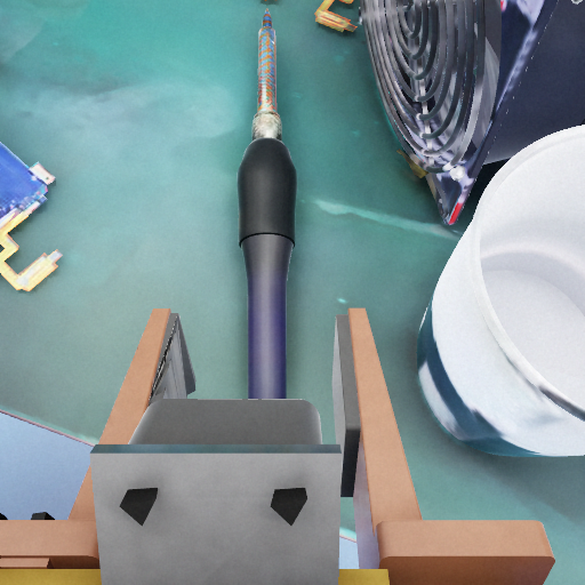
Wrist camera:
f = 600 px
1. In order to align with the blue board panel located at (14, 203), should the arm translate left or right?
left
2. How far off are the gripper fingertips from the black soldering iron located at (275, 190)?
8.7 cm
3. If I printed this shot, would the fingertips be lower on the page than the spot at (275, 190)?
yes
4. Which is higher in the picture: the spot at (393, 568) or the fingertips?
the fingertips
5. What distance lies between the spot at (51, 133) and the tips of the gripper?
16.9 cm
